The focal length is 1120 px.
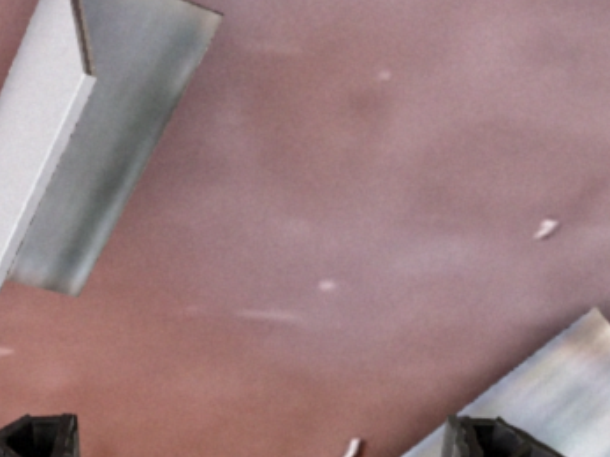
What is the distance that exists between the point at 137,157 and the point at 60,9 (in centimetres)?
3.7

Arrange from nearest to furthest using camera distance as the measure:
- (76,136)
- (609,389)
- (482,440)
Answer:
(482,440) → (76,136) → (609,389)

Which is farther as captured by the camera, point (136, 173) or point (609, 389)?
point (609, 389)

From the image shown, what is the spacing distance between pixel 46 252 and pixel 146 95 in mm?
33

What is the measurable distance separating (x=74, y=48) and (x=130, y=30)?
0.03 meters

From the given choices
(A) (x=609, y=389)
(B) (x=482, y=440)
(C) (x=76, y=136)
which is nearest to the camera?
(B) (x=482, y=440)

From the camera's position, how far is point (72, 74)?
0.425ft

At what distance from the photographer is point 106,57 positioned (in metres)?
0.16

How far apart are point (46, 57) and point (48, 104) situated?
0.034 feet

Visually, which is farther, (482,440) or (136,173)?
(136,173)

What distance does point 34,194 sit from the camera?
0.437 ft

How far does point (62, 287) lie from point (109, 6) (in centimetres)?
5.3

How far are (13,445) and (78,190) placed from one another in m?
0.06

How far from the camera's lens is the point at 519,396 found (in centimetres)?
22.6

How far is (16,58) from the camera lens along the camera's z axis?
160 millimetres

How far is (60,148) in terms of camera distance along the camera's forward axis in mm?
131

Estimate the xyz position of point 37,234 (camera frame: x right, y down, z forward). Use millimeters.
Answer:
(-44, 1, 180)

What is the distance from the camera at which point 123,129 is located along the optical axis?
0.17 meters

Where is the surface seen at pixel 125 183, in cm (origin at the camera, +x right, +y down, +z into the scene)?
(-2.9, -0.7, 17.8)

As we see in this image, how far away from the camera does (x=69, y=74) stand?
0.430ft

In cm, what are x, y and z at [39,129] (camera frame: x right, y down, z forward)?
(-3.3, -1.2, 13.7)

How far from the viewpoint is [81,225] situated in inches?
7.13
